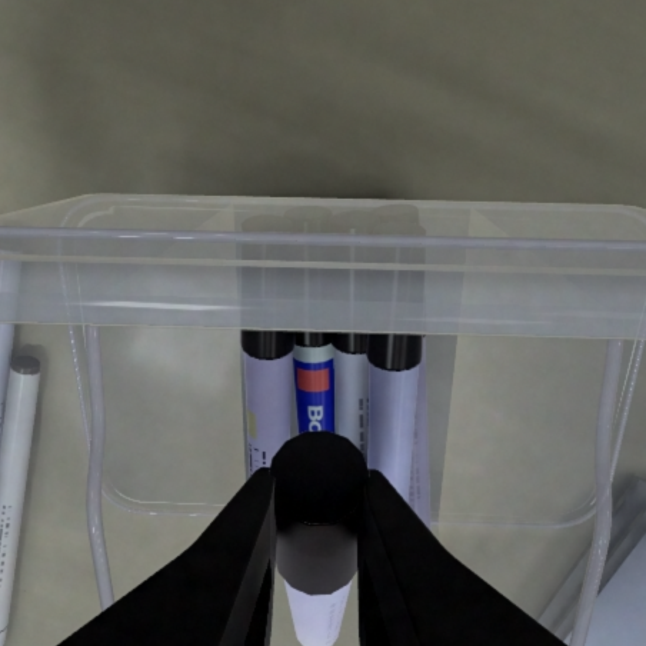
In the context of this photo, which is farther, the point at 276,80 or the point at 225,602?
the point at 276,80

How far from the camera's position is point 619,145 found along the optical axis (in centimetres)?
23.7

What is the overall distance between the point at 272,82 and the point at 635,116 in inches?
4.59

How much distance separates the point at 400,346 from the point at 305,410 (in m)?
0.05

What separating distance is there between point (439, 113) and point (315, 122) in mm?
40

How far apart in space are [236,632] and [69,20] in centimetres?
21.4

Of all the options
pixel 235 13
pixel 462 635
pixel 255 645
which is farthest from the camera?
pixel 235 13

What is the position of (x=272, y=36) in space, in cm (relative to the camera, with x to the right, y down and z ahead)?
(-1.6, -8.9, 22.9)

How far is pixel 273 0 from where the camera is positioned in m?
0.23

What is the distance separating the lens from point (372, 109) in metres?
0.24

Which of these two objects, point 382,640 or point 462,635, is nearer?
point 462,635

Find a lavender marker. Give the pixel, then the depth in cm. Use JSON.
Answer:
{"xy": [390, 445], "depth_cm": 24.2}

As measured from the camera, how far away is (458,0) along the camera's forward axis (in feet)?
0.73

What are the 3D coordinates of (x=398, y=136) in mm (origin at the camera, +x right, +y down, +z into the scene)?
(25, -61, 239)

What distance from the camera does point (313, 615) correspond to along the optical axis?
0.17 metres

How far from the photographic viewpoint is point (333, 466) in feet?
0.36

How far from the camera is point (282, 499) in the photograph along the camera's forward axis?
0.350 feet

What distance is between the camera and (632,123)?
234 mm
